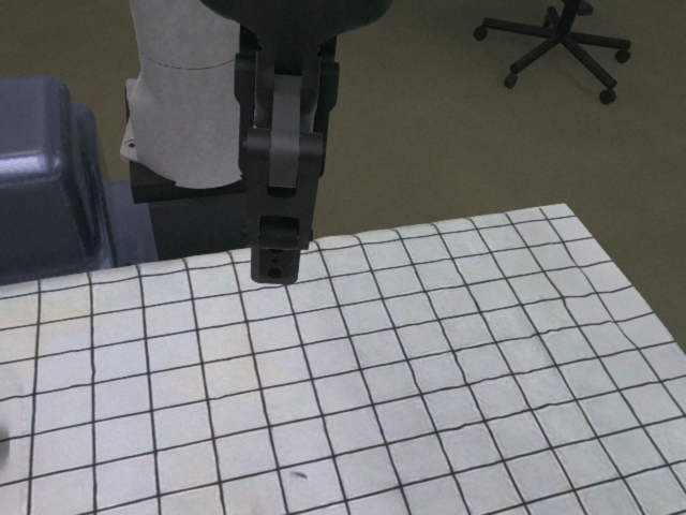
Pixel (215,158) is how far from the camera, in millimeters?

The distance between the lens and pixel (215,158) is 677 millimetres.

Pixel (302,149) is how far from pixel (343,15), in millimeters?

The distance separating pixel (343,15) and pixel (302,149) is roughly 46 millimetres.

what's the real distance pixel (182,77) to pixel (215,158)
I need it in millimeters.

The distance from pixel (182,77) to pixel (215,158) is 99 millimetres.

